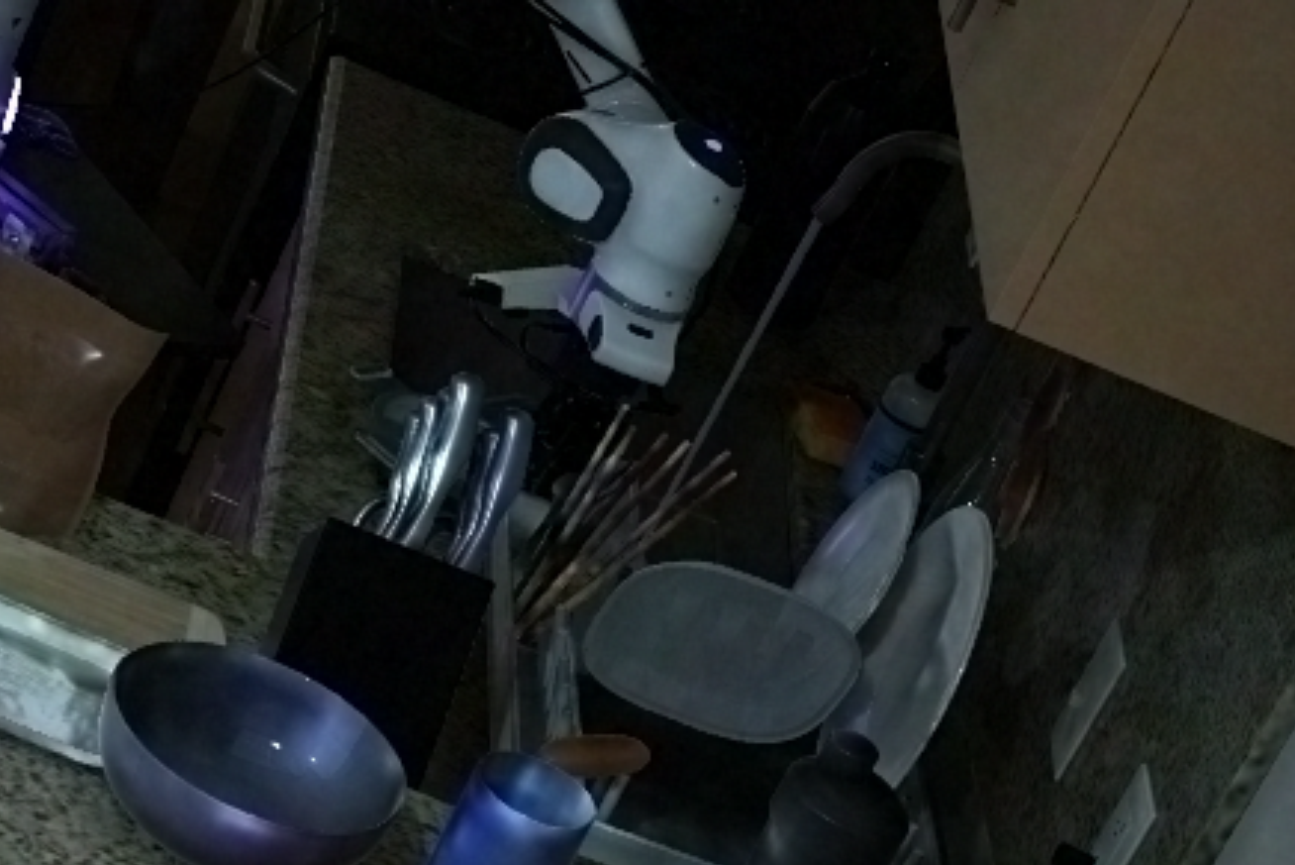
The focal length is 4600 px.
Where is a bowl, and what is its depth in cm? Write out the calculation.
Pixel: (295, 759)
Edge pixels: (104, 698), (384, 838)
Apparent size = sqrt((384 - 104)^2 + (838 - 698)^2) = 313 px
Actual size: about 19.9 cm
Distance from the camera = focal length * actual size / apparent size = 4600 * 19.9 / 313 = 292.5 cm
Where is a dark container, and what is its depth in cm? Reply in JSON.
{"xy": [833, 815], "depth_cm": 314.8}
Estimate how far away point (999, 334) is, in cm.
396.4
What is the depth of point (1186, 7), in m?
2.834
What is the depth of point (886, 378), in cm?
442.5
